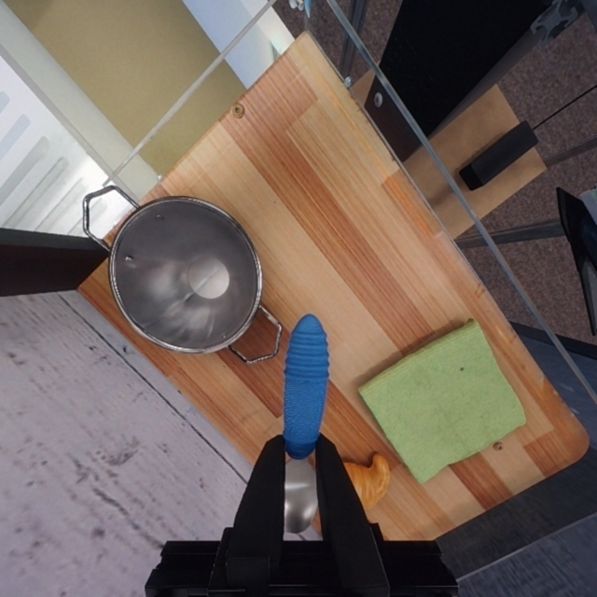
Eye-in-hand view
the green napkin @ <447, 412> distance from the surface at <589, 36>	117.6 cm
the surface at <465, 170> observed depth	42.0 cm
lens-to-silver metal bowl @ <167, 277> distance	13.7 cm
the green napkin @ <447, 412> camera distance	14.4 cm
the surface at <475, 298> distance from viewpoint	13.8 cm
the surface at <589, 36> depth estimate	52.9 cm
